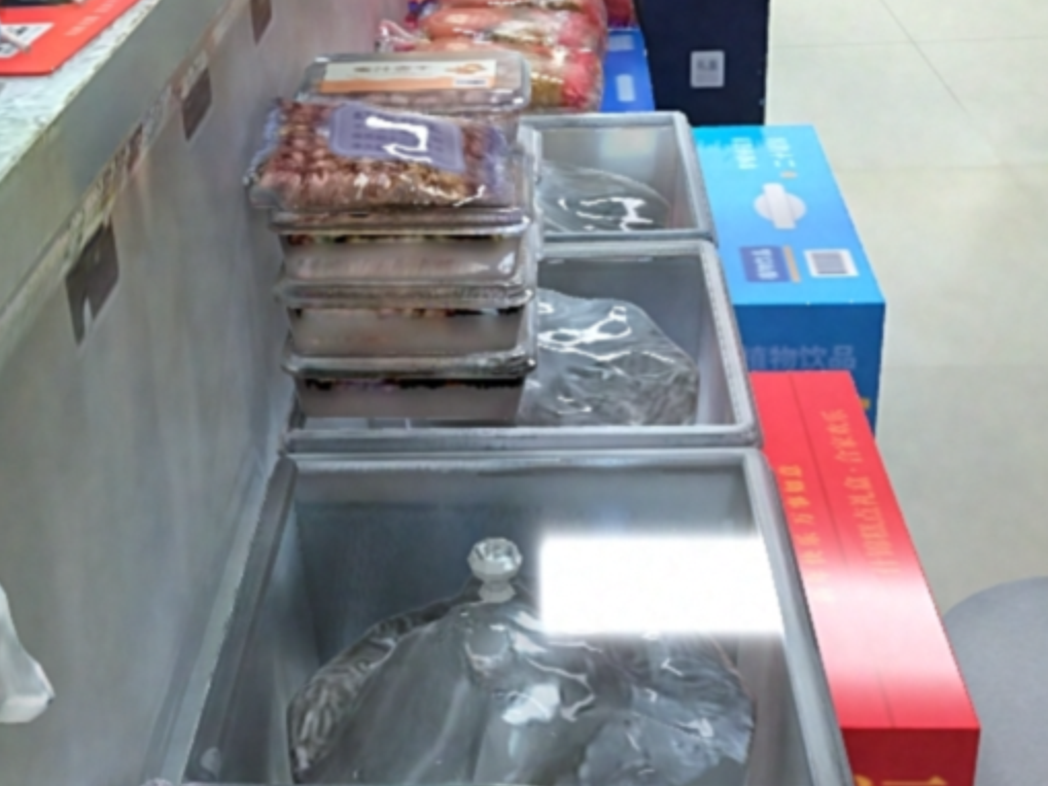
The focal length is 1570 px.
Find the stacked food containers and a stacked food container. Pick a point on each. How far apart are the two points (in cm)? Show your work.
Stacked food containers: at (472, 241), depth ≈ 88.6 cm
Stacked food container: at (480, 381), depth ≈ 92.5 cm
Difference across the image ≈ 8.1 cm
Depth difference = 92.5 − 88.6 = 3.9 cm
Distance = √(difference across the image² + depth difference²) = √(8.1² + 3.9²) = 9.0 cm
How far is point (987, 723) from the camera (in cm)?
114.9
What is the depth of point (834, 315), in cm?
117.0
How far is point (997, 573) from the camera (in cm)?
176.2
